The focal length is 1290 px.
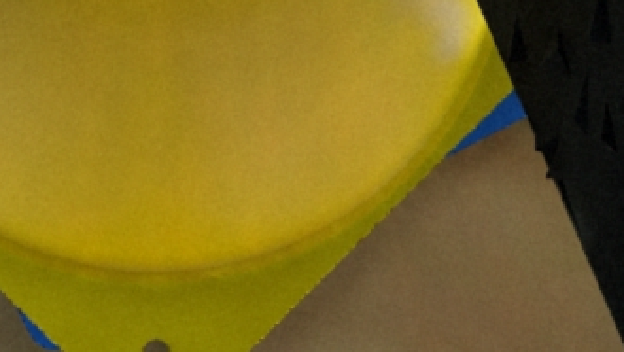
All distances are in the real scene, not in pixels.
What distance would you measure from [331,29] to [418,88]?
0.066 meters

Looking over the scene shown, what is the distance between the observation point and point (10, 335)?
0.879ft

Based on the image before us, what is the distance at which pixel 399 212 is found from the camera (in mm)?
274

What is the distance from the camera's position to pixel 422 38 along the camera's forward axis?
0.417 ft

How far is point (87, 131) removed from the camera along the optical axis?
0.355 ft

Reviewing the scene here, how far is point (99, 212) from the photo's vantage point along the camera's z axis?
0.513 feet

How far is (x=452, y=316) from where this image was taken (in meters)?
0.278

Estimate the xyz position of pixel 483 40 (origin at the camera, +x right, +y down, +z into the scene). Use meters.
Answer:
(0.029, -0.023, 0.226)

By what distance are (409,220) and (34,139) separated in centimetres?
16.3

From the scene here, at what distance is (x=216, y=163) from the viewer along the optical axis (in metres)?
0.124

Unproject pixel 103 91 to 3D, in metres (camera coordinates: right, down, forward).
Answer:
(-0.015, -0.006, 0.093)

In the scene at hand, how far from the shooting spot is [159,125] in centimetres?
10.4

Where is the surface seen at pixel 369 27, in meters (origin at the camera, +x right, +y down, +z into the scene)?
(0.004, -0.011, 0.099)

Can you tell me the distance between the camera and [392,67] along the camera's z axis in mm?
124
